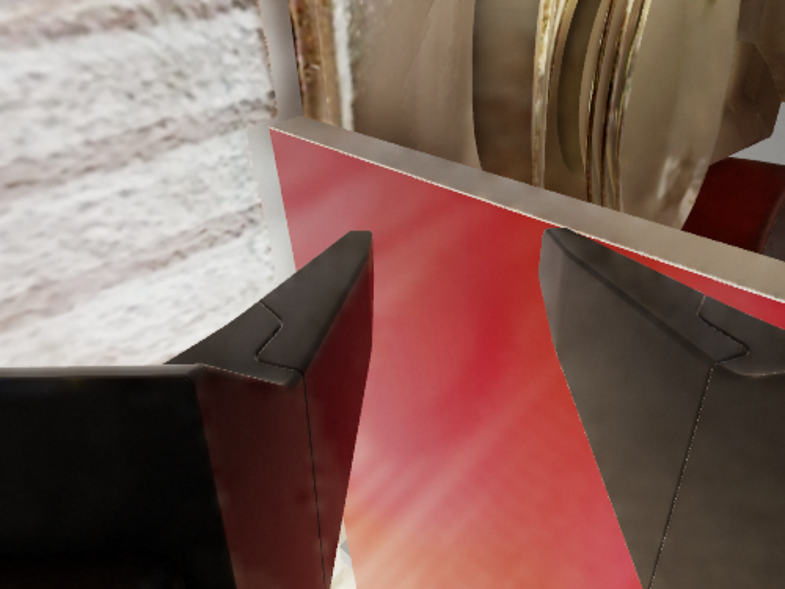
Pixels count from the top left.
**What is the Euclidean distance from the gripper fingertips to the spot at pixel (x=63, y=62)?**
21.2cm away.

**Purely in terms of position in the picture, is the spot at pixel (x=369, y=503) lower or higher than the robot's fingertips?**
The spot at pixel (x=369, y=503) is lower in the picture.

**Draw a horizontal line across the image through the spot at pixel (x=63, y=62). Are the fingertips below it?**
Yes.

